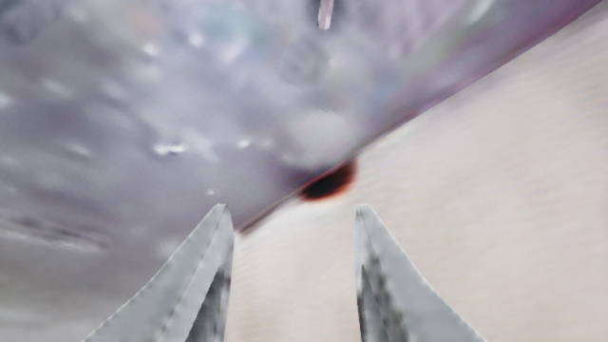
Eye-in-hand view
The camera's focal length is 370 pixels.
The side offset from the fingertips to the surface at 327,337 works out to 15 mm to the right.
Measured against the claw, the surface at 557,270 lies right.
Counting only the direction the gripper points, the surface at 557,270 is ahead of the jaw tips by 9 mm.
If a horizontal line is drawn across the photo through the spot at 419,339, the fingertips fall above it.
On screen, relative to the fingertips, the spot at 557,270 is lower.
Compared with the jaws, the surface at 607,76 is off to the right.
